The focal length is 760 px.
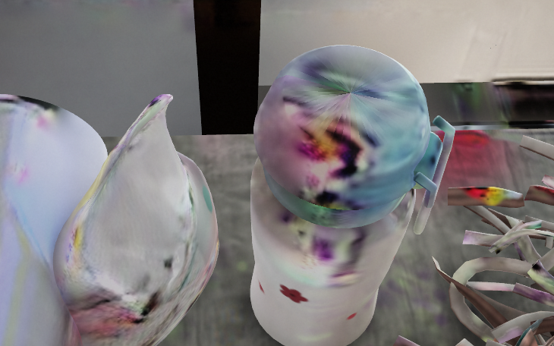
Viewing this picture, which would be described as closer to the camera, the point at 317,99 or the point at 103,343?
the point at 317,99

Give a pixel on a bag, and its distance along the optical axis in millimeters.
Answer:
(140,249), 351 millimeters

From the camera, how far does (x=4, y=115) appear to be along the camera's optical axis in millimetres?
387

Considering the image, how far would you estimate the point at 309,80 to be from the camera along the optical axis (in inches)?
11.73

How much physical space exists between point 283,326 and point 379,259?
0.091 m

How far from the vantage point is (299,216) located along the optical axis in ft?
1.040

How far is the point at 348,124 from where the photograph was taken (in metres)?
0.286

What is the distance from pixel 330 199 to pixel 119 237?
4.24 inches

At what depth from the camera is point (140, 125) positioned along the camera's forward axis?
1.217ft

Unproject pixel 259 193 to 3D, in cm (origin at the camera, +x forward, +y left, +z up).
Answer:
(33.4, 0.8, -0.9)

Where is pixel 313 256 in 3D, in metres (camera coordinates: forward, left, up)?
(0.328, -0.016, -0.036)

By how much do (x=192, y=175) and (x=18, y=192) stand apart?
0.085 metres

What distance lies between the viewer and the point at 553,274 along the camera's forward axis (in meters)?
0.419

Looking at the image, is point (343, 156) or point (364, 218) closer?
point (343, 156)

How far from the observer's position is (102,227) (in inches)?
13.40

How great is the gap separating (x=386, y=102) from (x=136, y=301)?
0.154 m

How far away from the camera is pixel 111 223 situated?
1.123ft

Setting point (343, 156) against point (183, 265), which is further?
point (183, 265)
